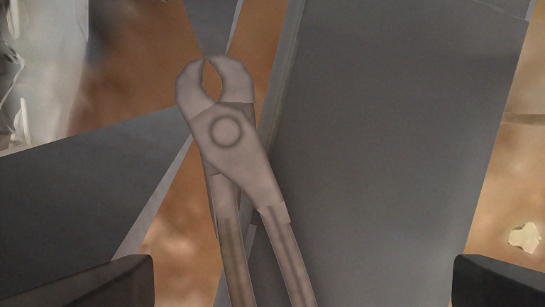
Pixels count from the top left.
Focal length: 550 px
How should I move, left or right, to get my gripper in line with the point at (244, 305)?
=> Left
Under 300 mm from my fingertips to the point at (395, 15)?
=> Yep
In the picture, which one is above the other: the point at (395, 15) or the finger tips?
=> The point at (395, 15)
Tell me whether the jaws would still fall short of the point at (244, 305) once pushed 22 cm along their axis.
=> Nope
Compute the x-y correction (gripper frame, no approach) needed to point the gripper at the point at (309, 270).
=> 0.9 cm to the right, 4.3 cm down
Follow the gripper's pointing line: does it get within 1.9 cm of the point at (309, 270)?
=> Nope
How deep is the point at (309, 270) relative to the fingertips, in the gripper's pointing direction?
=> 10.9 cm
